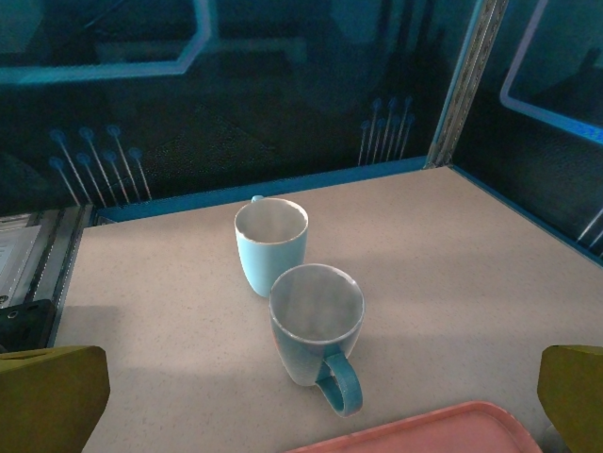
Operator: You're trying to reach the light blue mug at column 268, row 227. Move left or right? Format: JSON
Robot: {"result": "left"}
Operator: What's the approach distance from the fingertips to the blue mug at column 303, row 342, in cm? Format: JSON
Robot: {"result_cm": 14.8}
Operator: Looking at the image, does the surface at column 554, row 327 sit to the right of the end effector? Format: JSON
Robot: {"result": true}
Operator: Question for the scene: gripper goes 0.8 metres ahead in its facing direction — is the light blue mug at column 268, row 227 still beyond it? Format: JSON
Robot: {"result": false}
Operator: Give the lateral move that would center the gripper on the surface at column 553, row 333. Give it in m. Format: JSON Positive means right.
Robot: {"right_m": 0.291}
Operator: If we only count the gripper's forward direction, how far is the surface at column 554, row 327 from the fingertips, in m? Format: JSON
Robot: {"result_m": 0.278}
